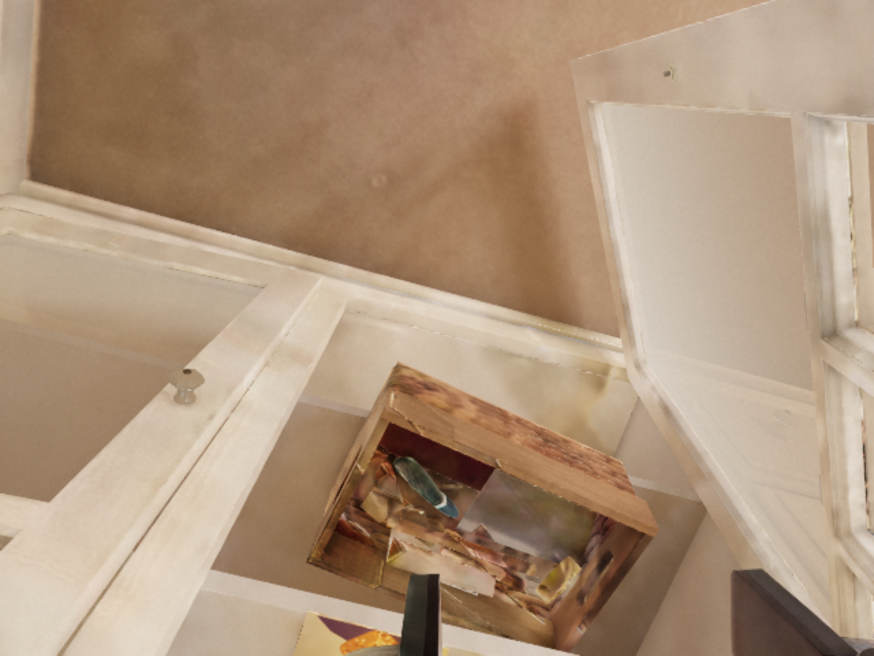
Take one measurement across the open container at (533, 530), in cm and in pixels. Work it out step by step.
True size ≈ 29.9 cm
Opposite edges: (346, 459), (619, 582)
Size in the image = √((619 - 346)² + (582 - 459)²) = 299 px
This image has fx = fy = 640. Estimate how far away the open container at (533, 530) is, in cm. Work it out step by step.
Depth = focal length · true size / size in the image = 640 · 29.9 / 299 = 64.0 cm
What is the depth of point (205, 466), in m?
0.526
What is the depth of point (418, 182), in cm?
102.8
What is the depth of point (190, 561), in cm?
43.0
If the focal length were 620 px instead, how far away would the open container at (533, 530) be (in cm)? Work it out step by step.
Depth = focal length · true size / size in the image = 620 · 29.9 / 299 = 62.0 cm
